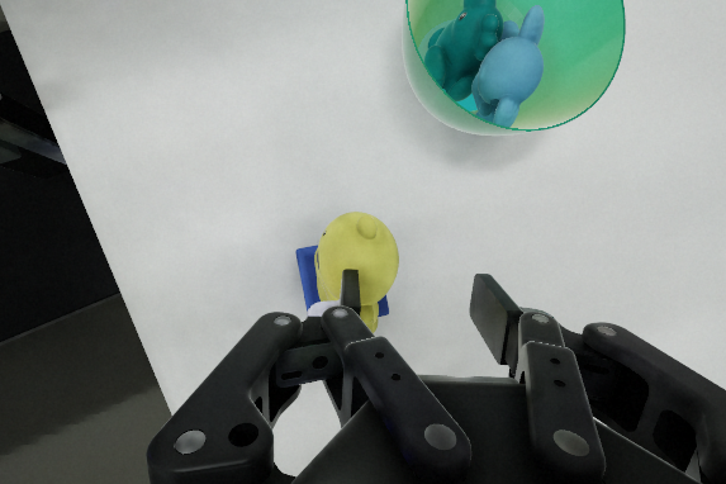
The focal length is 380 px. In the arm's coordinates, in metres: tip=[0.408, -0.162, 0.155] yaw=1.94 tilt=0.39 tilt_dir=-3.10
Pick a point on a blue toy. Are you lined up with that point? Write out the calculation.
Blue toy: pixel (521, 74)
Where the gripper would land: (376, 276)
Error right in the picture ≈ 0.081 m
Error up in the picture ≈ 0.128 m
Picture right, in the arm's axes = (cos(yaw), sin(yaw)) = (cos(1.94), sin(1.94)) = (-0.361, 0.933)
Picture up, in the arm's axes = (-sin(yaw), cos(yaw)) = (-0.933, -0.361)
Move = error right × picture right + error up × picture up = 0.081 × (-0.361, 0.933) + 0.128 × (-0.933, -0.361) = (-0.149, 0.029) m
Goal = tip + move = (0.408, -0.162) + (-0.149, 0.029) = (0.259, -0.133) m
Length of the move = √((-0.149)² + 0.029²) = 0.152 m
Lined up (within 0.02 m)? 0.152 ≥ 0.02, so no
